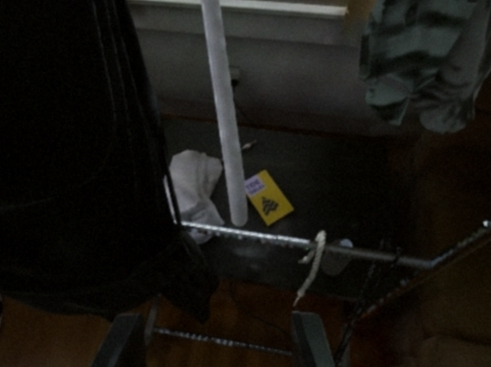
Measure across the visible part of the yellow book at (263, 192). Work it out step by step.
Actual size ≈ 17.3 cm
Endpoints: (253, 177), (280, 218)
Apparent size = √((280 - 253)² + (218 - 177)²) = 49 px
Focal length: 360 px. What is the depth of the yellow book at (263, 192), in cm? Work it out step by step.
Depth = focal length · actual size / apparent size = 360 · 17.3 / 49 = 127.1 cm
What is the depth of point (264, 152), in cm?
132.0
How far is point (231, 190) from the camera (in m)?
0.141
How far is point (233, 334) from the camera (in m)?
1.376
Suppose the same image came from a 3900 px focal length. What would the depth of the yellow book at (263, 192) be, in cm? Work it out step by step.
Depth = focal length · actual size / apparent size = 3900 · 17.3 / 49 = 1376.9 cm
